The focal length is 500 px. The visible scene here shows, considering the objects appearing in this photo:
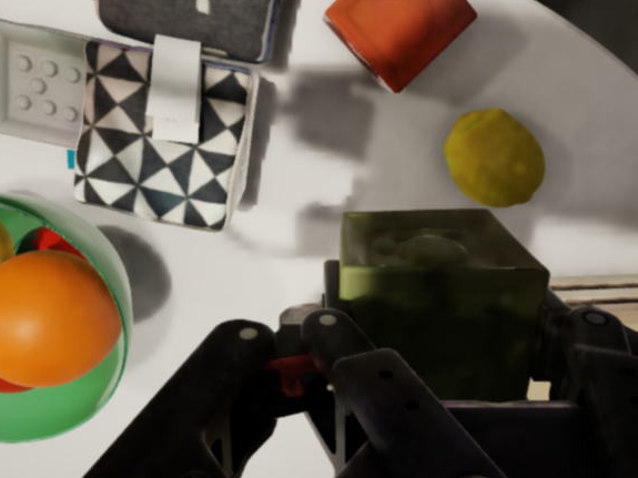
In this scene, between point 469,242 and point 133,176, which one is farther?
point 133,176

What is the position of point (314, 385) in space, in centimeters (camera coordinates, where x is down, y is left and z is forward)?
(3.4, 0.1, 11.6)

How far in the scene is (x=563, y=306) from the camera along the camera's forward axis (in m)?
0.13

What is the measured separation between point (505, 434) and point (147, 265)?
0.999ft

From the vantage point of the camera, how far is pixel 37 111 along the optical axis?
0.862 ft

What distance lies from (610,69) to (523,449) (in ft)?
0.99

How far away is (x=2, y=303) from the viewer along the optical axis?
22.9 cm

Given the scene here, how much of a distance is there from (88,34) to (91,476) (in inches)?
11.49

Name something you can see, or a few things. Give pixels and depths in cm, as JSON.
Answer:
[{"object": "yellow fruit", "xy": [498, 140], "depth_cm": 27.4}, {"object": "red-orange cube", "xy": [371, 22], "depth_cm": 25.1}, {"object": "orange fruit", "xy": [34, 336], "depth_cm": 22.9}]

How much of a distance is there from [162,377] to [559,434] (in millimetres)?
344

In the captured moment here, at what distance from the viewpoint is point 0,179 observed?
32.6 cm

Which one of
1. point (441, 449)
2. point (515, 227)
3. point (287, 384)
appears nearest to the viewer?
point (441, 449)

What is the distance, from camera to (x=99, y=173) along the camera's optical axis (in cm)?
24.2

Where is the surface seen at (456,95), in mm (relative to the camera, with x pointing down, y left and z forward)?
(-88, -85, 313)

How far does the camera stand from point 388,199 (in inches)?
13.20

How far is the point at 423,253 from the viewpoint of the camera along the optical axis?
0.15 meters

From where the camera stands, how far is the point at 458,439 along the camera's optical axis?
0.07m

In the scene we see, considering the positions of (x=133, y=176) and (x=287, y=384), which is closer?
(x=287, y=384)
